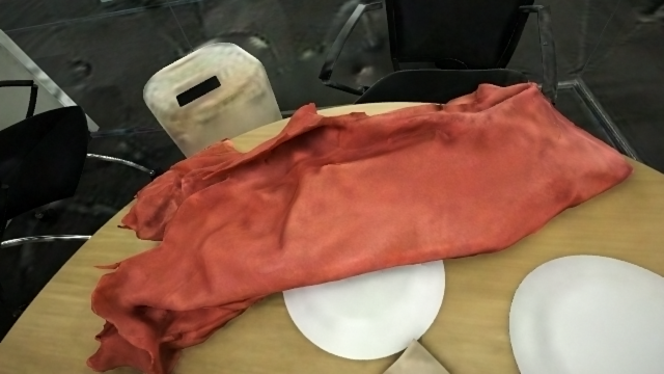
Query: Between the red cloth seen at x=453, y=194 and the chair seen at x=55, y=156, which is nearer the lens? Answer in a sentence.
Result: The closer one is the red cloth.
Query: Please compute the straight-line distance between the red cloth seen at x=453, y=194 and the chair seen at x=55, y=156. Tell me briefly.
Result: About 1214 millimeters.
Query: What's the as-the-crow-flies distance from the surface at x=402, y=196 to the surface at x=548, y=282? Tell me briefly.
Result: Close to 175 millimeters.
Query: Depth estimate for the surface at x=19, y=261, please. Tell me briefly.
Result: Approximately 1393 millimeters.
